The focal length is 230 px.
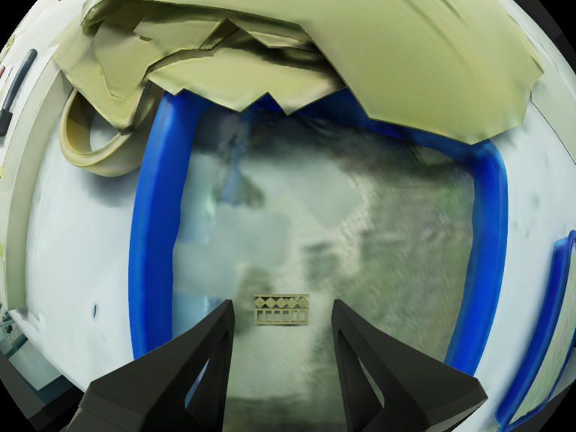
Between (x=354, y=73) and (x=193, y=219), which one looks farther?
(x=193, y=219)

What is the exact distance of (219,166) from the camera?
0.383 ft

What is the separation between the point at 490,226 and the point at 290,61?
154 mm

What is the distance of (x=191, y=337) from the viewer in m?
0.06

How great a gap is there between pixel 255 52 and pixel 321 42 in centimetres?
3.4

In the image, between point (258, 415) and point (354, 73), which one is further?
point (258, 415)

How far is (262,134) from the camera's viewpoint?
0.382 feet

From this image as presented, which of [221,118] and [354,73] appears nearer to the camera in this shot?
[354,73]

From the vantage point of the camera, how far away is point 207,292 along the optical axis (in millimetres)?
110

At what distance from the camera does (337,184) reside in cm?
11.7

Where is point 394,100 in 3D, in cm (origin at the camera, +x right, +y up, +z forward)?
(4.9, 5.3, 8.7)

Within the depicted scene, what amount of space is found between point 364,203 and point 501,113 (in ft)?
0.46

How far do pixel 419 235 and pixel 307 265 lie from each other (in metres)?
0.07

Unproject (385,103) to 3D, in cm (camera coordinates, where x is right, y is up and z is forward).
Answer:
(4.4, 5.1, 8.8)

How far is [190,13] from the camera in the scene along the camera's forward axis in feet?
0.26

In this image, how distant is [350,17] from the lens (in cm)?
7.7

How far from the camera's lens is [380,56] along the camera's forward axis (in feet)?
0.27
